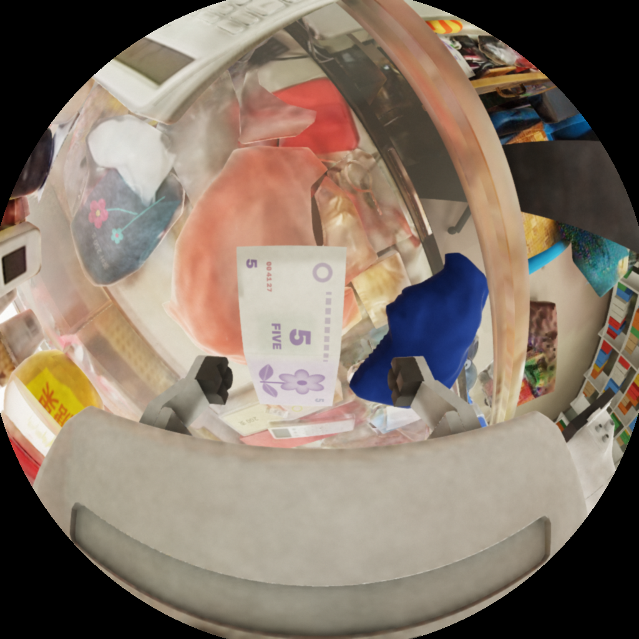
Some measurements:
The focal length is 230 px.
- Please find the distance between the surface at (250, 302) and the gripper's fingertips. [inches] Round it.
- Roughly 2 inches.
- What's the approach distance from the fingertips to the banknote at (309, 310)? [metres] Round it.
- Roughly 0.04 metres.
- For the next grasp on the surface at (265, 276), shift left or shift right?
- Left.
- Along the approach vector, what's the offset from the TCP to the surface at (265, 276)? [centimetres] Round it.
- Roughly 4 centimetres.
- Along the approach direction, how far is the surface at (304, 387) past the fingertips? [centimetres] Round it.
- Roughly 4 centimetres.
